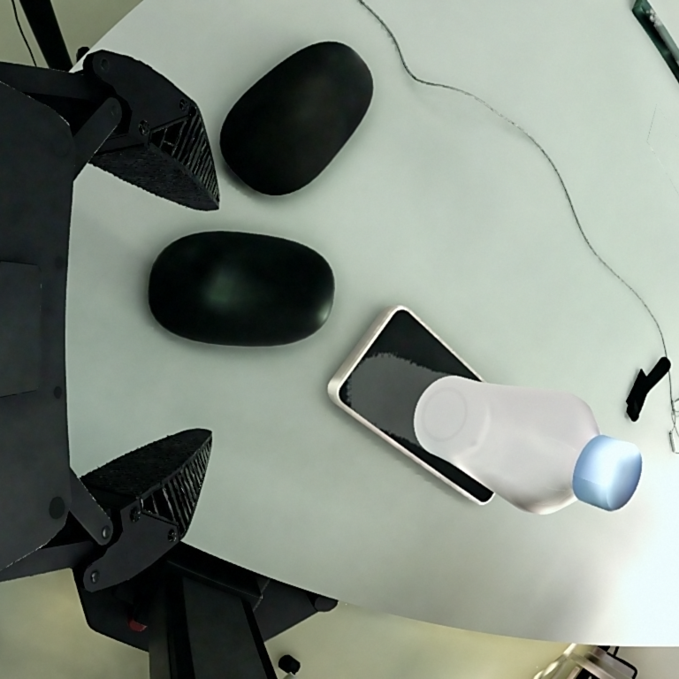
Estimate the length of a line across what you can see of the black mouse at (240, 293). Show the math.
Physical size: about 6.3 cm
Edges: (234, 346), (248, 232)
Size in the image = sqrt((248 - 234)^2 + (346 - 232)^2) = 115 px
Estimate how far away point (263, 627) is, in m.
0.73
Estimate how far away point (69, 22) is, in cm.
69.5
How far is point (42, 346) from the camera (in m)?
0.06
